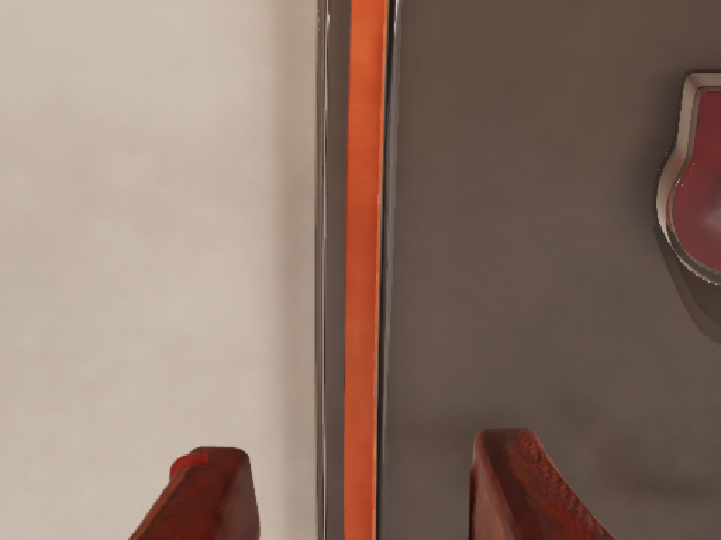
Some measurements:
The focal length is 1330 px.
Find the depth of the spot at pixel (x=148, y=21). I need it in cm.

23.2 cm

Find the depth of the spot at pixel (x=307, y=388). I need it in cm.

26.5 cm

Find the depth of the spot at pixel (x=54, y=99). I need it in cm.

23.8 cm

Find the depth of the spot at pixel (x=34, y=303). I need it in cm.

25.6 cm

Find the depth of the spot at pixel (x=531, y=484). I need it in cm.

15.8 cm

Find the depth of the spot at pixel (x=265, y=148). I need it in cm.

24.2 cm

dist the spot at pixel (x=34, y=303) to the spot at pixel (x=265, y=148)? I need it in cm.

5.6 cm

